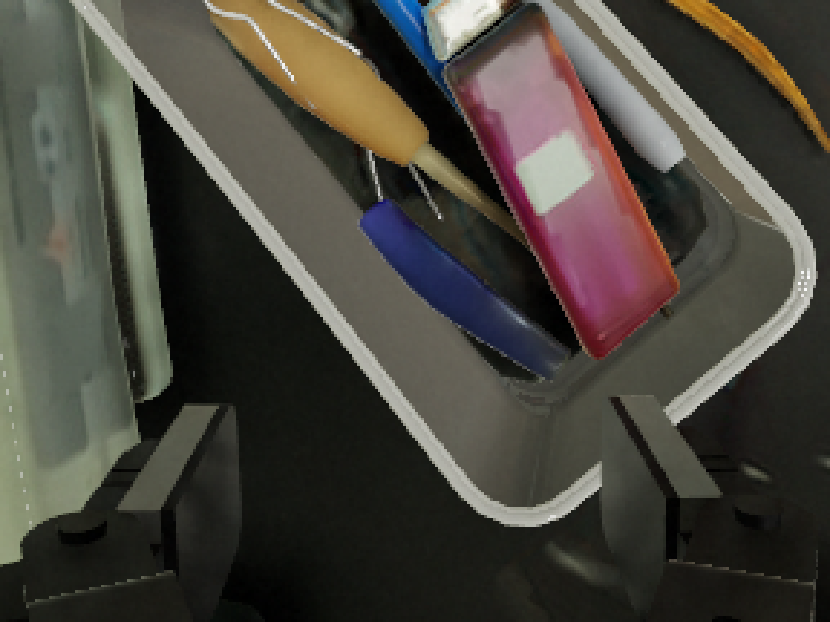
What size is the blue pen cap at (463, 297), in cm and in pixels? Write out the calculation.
Actual size ~ 5.5 cm
Endpoints: (365, 213), (555, 376)
Size in the image = sqrt((555 - 365)**2 + (376 - 213)**2) = 250 px
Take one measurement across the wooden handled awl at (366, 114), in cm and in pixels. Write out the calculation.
Actual size ~ 1.5 cm
Endpoints: (348, 138), (388, 85)
Size in the image = sqrt((388 - 348)**2 + (138 - 85)**2) = 66 px
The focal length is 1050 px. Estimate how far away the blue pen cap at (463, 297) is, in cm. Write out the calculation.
Distance from the camera = focal length * actual size / size in the image = 1050 * 5.5 / 250 = 23.1 cm
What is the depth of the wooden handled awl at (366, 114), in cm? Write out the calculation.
Distance from the camera = focal length * actual size / size in the image = 1050 * 1.5 / 66 = 23.9 cm
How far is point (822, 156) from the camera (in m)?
0.23
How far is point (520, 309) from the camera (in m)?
0.23
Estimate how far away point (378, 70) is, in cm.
23.9
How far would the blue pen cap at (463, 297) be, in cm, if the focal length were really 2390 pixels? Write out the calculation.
Distance from the camera = focal length * actual size / size in the image = 2390 * 5.5 / 250 = 52.6 cm
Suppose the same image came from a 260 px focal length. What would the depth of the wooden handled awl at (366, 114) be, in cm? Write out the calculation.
Distance from the camera = focal length * actual size / size in the image = 260 * 1.5 / 66 = 5.9 cm
